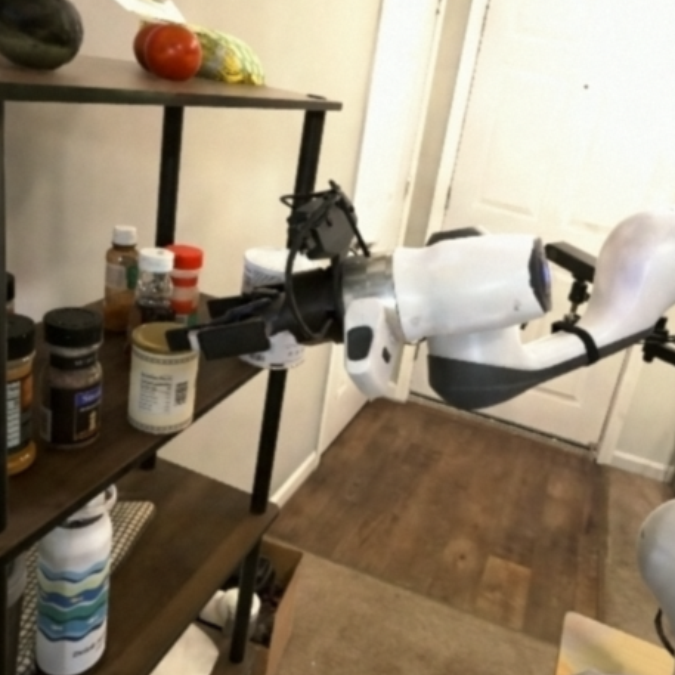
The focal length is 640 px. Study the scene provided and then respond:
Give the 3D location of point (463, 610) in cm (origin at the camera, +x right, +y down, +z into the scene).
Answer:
(38.5, 82.7, 197.3)

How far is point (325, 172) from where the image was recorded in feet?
6.232

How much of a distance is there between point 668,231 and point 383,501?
6.409ft

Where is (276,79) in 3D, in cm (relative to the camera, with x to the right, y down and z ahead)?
(-14.3, -61.6, 149.2)

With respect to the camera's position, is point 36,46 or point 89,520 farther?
point 89,520

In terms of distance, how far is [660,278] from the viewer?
0.642 m

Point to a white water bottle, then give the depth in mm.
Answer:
[79,569], 750 mm

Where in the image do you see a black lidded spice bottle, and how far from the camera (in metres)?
(77, 396), 0.628 metres

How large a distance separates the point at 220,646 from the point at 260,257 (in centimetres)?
84.2

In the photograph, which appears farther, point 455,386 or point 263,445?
point 263,445

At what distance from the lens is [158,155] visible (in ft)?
3.901

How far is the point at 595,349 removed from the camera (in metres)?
0.648

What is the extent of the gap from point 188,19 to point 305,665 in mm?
1568

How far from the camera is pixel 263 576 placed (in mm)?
1638

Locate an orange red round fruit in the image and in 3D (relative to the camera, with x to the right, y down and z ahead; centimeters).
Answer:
[179,62], at (-15.8, -27.7, 63.6)

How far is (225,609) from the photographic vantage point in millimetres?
1555

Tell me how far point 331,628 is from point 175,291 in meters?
1.350

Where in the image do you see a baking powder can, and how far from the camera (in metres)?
[157, 374], 0.668 metres

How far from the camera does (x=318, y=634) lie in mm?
1840

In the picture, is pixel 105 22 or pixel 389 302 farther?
pixel 105 22

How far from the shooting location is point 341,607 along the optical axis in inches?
76.24
